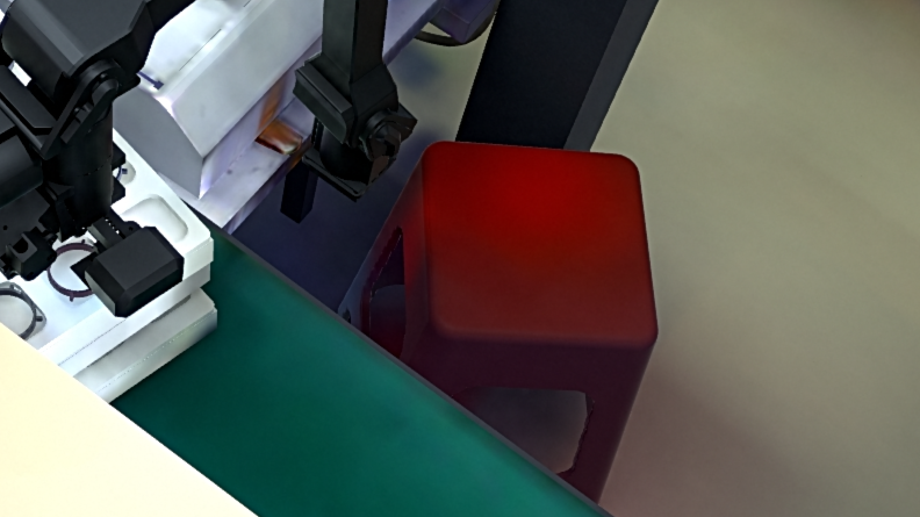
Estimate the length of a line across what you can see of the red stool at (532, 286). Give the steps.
True span ≈ 32.0 cm
Opposite edges: (479, 385), (605, 153)
Span in pixels = √((605 - 479)² + (385 - 153)²) = 264 px
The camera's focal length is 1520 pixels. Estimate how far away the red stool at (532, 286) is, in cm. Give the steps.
Depth = focal length · true span / span in pixels = 1520 · 32.0 / 264 = 184.2 cm
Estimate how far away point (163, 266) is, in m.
1.064
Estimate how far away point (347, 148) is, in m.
1.332
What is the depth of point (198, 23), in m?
1.443
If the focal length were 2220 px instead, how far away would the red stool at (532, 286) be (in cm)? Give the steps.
Depth = focal length · true span / span in pixels = 2220 · 32.0 / 264 = 269.1 cm
